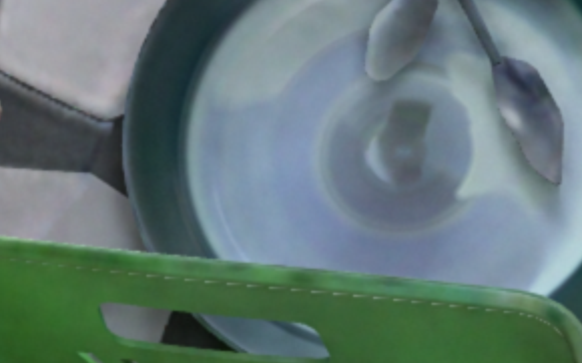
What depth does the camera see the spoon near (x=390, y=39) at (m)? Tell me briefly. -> The spoon near (x=390, y=39) sits 1.36 m from the camera.
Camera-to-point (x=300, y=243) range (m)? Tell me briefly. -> The estimated depth of point (x=300, y=243) from the camera is 1.34 m.
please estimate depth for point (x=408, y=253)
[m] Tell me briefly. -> The depth of point (x=408, y=253) is 1.32 m.
